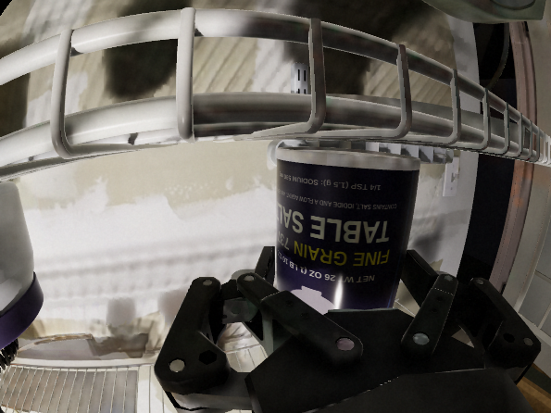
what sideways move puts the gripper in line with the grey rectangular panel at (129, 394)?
Left by 32.3 centimetres

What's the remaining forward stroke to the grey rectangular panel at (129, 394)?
2.1 centimetres

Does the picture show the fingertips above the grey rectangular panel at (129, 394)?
Yes

